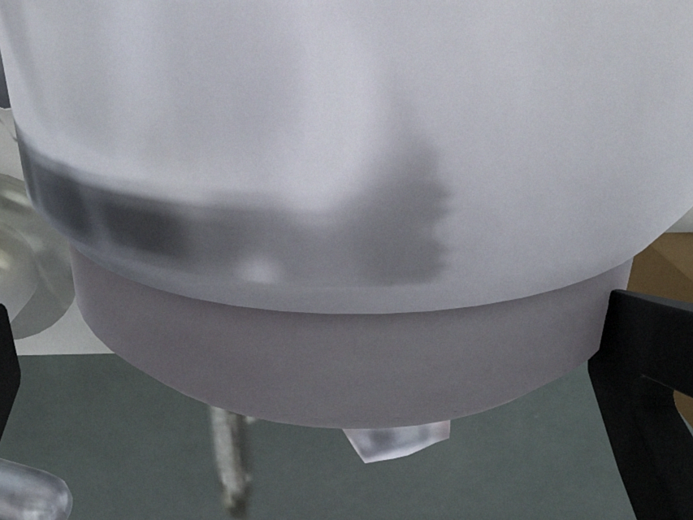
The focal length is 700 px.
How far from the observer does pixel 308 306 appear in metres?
0.08

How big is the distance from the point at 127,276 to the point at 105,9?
0.114ft

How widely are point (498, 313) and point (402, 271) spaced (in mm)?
19

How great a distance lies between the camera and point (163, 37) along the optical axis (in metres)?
0.07

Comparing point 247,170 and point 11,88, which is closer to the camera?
point 247,170

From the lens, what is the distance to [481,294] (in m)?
0.08

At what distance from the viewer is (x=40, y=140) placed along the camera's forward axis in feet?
0.29

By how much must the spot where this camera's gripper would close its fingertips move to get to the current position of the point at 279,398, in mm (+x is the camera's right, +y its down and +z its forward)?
(-2, 6, -18)

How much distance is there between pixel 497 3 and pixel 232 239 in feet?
0.12

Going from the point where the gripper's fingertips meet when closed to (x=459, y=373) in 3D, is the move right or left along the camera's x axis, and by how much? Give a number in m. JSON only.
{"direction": "right", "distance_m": 0.021}

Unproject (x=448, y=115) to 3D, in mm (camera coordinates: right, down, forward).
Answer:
(10, -14, 69)

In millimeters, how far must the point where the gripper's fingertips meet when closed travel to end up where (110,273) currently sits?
30

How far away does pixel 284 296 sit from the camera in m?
0.08

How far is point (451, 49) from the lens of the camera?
6.7cm

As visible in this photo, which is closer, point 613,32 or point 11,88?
point 613,32

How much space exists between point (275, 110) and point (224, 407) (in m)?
0.05

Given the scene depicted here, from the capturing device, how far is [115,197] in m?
0.08

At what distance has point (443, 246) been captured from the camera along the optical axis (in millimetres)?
75

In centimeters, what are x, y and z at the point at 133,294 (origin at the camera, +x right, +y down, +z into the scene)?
(-2.9, 0.5, 9.3)

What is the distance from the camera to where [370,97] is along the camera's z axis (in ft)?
0.22

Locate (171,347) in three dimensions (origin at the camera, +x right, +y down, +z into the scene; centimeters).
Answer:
(-2.3, 1.2, 9.2)

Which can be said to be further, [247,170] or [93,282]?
[93,282]
